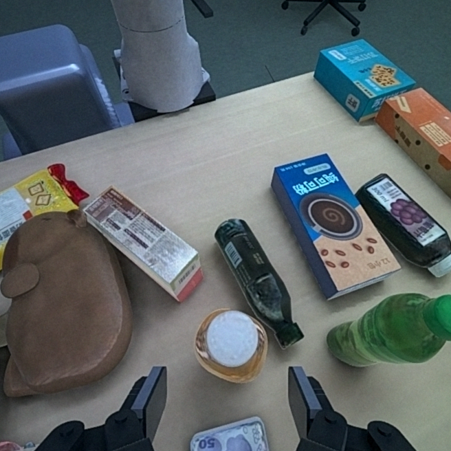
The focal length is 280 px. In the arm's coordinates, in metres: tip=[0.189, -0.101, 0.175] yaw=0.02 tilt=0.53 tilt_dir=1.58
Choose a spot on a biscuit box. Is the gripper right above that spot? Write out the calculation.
Biscuit box: pixel (135, 225)
Going straight down, the gripper lands at: (228, 379)
Error right in the picture ≈ -0.113 m
Error up in the picture ≈ 0.161 m
Picture right, in the arm's axes = (cos(yaw), sin(yaw)) = (cos(0.02), sin(0.02)) = (1.000, 0.020)
Picture up, in the arm's axes = (-sin(yaw), cos(yaw)) = (-0.020, 1.000)
Move = error right * picture right + error up * picture up = -0.113 * (1.000, 0.020) + 0.161 * (-0.020, 1.000) = (-0.116, 0.159) m
New position = tip + move = (0.189, -0.101) + (-0.116, 0.159) = (0.073, 0.058) m
Distance to move = sqrt((-0.116)^2 + 0.159^2) = 0.197 m
Lined up (within 0.02 m)? 0.197 >= 0.02, so no
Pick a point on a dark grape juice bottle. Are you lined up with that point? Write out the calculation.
Dark grape juice bottle: pixel (398, 209)
Going straight down, the gripper lands at: (228, 379)
Error right in the picture ≈ 0.244 m
Error up in the picture ≈ 0.214 m
Picture right, in the arm's axes = (cos(yaw), sin(yaw)) = (cos(0.02), sin(0.02)) = (1.000, 0.020)
Picture up, in the arm's axes = (-sin(yaw), cos(yaw)) = (-0.020, 1.000)
Move = error right * picture right + error up * picture up = 0.244 * (1.000, 0.020) + 0.214 * (-0.020, 1.000) = (0.240, 0.219) m
New position = tip + move = (0.189, -0.101) + (0.240, 0.219) = (0.429, 0.118) m
Distance to move = sqrt(0.240^2 + 0.219^2) = 0.325 m
Lined up (within 0.02 m)? 0.325 >= 0.02, so no
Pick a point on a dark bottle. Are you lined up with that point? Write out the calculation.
Dark bottle: pixel (249, 254)
Going straight down, the gripper lands at: (228, 379)
Error right in the picture ≈ 0.027 m
Error up in the picture ≈ 0.140 m
Picture right, in the arm's axes = (cos(yaw), sin(yaw)) = (cos(0.02), sin(0.02)) = (1.000, 0.020)
Picture up, in the arm's axes = (-sin(yaw), cos(yaw)) = (-0.020, 1.000)
Move = error right * picture right + error up * picture up = 0.027 * (1.000, 0.020) + 0.140 * (-0.020, 1.000) = (0.024, 0.141) m
New position = tip + move = (0.189, -0.101) + (0.024, 0.141) = (0.213, 0.040) m
Distance to move = sqrt(0.024^2 + 0.141^2) = 0.143 m
Lined up (within 0.02 m)? 0.143 >= 0.02, so no
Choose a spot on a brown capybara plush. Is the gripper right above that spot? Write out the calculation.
Brown capybara plush: pixel (71, 336)
Going straight down, the gripper lands at: (228, 379)
Error right in the picture ≈ -0.165 m
Error up in the picture ≈ 0.038 m
Picture right, in the arm's axes = (cos(yaw), sin(yaw)) = (cos(0.02), sin(0.02)) = (1.000, 0.020)
Picture up, in the arm's axes = (-sin(yaw), cos(yaw)) = (-0.020, 1.000)
Move = error right * picture right + error up * picture up = -0.165 * (1.000, 0.020) + 0.038 * (-0.020, 1.000) = (-0.166, 0.035) m
New position = tip + move = (0.189, -0.101) + (-0.166, 0.035) = (0.023, -0.066) m
Distance to move = sqrt((-0.166)^2 + 0.035^2) = 0.170 m
Lined up (within 0.02 m)? 0.170 >= 0.02, so no
